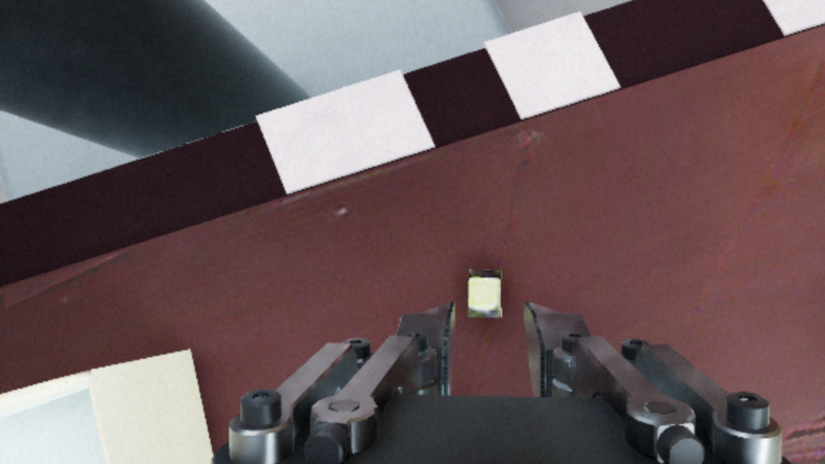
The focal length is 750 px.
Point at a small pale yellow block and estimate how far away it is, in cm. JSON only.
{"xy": [490, 298], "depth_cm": 25.5}
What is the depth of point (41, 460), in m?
0.27
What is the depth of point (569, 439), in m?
0.13
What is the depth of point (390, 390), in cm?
14.1
